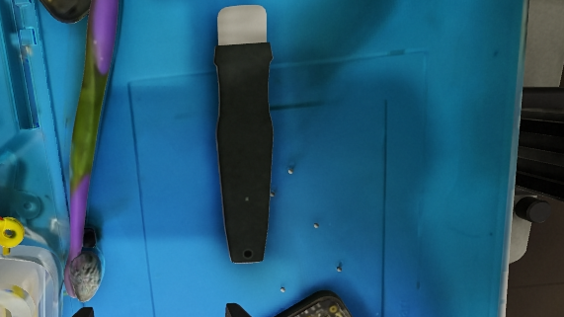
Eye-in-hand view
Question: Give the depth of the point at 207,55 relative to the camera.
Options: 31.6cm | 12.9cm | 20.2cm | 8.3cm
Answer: 20.2cm

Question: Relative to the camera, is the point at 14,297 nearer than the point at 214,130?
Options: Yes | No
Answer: Yes

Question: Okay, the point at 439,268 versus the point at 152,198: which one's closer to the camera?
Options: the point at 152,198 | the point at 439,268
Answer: the point at 152,198

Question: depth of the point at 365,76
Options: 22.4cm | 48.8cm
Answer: 22.4cm

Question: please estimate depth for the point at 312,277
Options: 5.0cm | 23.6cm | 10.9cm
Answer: 23.6cm

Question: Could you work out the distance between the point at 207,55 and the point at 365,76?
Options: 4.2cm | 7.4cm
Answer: 7.4cm

